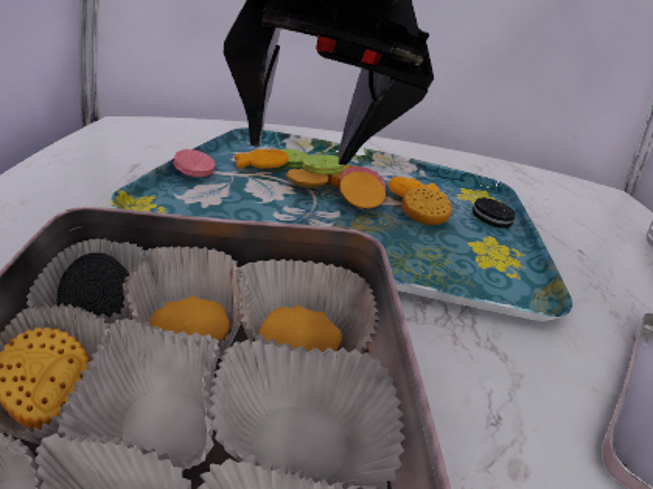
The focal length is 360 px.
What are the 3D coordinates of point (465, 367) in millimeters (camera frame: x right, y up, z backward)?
(78, -70, -184)

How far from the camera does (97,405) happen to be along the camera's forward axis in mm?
115

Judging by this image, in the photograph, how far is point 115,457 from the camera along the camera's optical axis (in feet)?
0.304

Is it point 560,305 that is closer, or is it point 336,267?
point 336,267

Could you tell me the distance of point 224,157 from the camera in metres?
0.399

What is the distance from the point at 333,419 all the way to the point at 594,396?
0.534ft

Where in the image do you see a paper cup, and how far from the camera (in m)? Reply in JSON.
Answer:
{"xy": [137, 365], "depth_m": 0.144}

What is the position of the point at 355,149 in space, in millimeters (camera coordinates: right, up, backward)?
(17, 58, -213)

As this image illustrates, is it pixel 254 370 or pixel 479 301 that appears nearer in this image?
pixel 254 370

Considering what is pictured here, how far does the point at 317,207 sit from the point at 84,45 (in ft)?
1.908

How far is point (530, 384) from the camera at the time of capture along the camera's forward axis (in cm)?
17.4

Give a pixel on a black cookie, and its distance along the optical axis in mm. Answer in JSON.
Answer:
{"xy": [504, 218], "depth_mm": 324}

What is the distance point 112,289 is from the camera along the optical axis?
0.163 m

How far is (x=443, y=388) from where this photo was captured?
17.1cm

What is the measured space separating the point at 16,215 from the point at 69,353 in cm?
23.8

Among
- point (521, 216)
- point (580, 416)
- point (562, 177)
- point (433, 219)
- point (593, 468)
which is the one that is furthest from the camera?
point (562, 177)

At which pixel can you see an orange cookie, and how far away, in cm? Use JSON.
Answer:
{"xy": [363, 193], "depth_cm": 32.2}

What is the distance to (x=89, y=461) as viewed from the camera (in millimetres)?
91

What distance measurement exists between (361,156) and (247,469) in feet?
1.312

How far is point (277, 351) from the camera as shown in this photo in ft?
0.458
